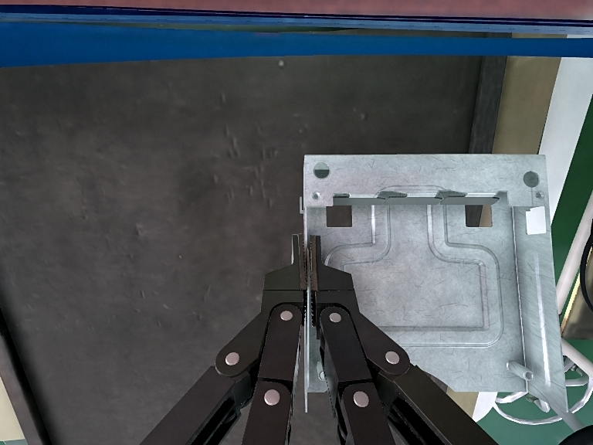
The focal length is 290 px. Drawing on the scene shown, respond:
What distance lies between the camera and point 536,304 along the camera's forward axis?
137 millimetres

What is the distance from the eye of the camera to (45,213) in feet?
0.881

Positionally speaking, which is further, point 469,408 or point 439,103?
point 469,408

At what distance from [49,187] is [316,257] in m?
0.274

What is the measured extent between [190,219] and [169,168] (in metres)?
0.050

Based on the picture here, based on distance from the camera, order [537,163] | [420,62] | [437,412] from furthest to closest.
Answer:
[420,62] > [537,163] > [437,412]

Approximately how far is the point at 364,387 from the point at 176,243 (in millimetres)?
243

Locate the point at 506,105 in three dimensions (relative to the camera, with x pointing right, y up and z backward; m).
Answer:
(0.179, 0.100, -0.245)

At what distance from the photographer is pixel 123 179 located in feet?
0.852

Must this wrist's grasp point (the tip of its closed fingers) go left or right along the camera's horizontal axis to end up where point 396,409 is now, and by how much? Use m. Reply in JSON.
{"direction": "right", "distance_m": 0.024}

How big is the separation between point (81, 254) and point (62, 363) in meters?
0.143

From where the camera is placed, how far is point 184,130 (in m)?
0.249

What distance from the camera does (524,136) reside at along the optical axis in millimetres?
253

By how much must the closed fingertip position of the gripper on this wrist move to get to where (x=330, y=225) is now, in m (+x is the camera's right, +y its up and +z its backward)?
(0.028, 0.010, -0.140)

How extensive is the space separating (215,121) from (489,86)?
229 millimetres

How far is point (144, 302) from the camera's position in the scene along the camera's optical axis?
11.78 inches

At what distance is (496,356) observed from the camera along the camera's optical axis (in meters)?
0.146

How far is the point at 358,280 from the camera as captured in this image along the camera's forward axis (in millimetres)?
150

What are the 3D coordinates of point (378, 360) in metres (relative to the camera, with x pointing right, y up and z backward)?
(0.024, -0.040, -0.084)

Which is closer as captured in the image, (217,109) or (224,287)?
(217,109)

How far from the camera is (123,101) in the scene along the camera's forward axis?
0.242 m

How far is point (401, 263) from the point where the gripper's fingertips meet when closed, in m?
0.051

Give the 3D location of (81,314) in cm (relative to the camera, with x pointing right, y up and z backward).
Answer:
(-22.6, -9.6, -30.3)

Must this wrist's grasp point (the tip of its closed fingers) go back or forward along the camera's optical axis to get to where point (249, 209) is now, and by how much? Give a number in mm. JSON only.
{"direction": "forward", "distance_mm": 133}

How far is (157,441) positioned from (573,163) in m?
1.406

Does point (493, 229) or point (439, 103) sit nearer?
point (493, 229)

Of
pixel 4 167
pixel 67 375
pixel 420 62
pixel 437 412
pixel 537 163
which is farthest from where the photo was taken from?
pixel 67 375
